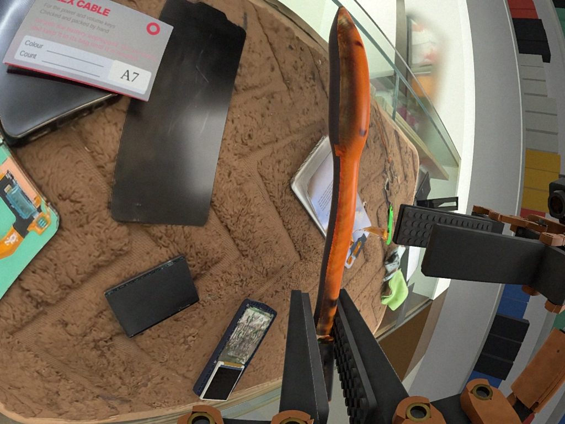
Question: Pixel (246,93) vs the parts packet at (67,51): how much deeper into the scene is the first?
Answer: 0.107 m.

Question: Give me the depth of the black screen sheet at (155,168).
Answer: 0.163 m.

Question: Say whether the small black battery at (152,302) is located less than 0.1 m from the camera that shot this.
Answer: No.

Question: What depth does the camera see the light green cloth at (395,281) at?
Answer: 0.481 m.

Question: Give me the depth of the dark blue phone chassis at (213,360).
Answer: 0.213 m.

Question: between pixel (287,8) and pixel (83,42) which is further from camera
Answer: Pixel (287,8).

Question: What distance separates the light green cloth at (395,281) from pixel (180,328)?
Answer: 0.419 m.

